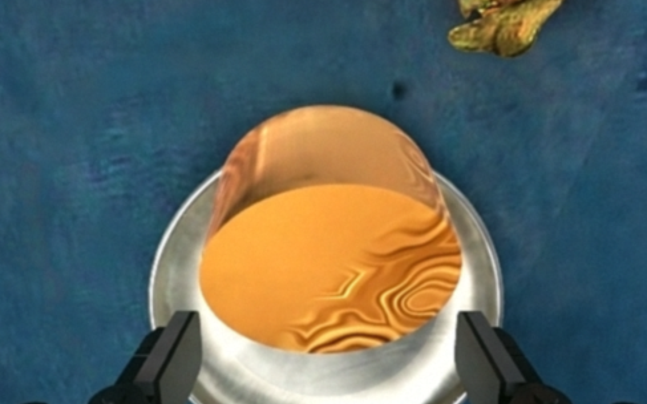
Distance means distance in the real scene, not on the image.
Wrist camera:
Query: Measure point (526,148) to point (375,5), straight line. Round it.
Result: 8 cm
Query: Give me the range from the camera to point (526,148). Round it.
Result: 18 cm
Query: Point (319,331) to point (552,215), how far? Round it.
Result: 10 cm
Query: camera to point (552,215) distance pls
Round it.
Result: 18 cm
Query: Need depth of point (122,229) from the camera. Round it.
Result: 18 cm
